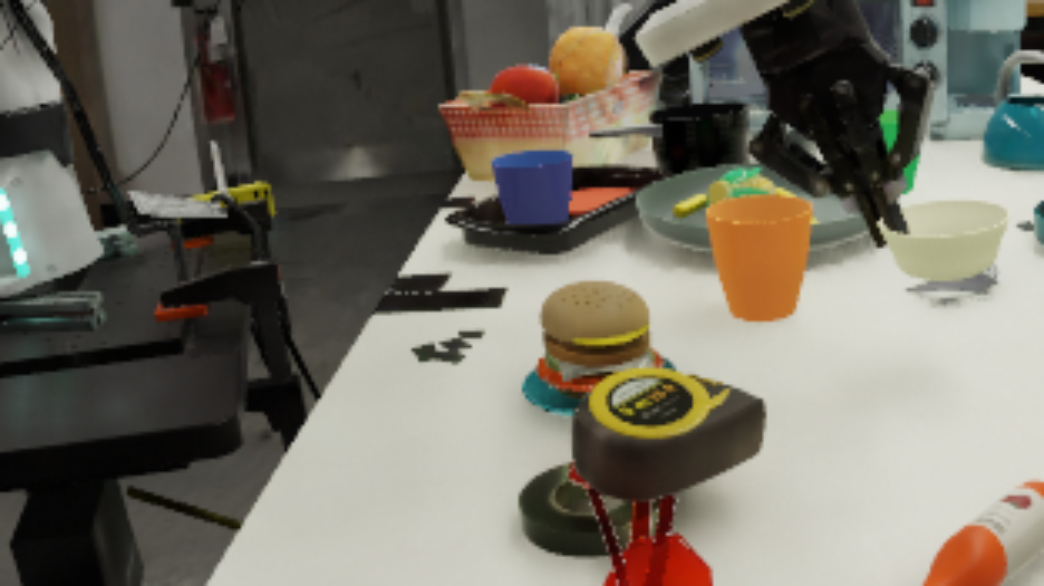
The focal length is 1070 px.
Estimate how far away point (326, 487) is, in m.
0.58
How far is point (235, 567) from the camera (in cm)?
49.7
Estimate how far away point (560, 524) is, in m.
0.50
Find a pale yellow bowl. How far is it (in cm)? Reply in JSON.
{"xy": [962, 226], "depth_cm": 66.8}
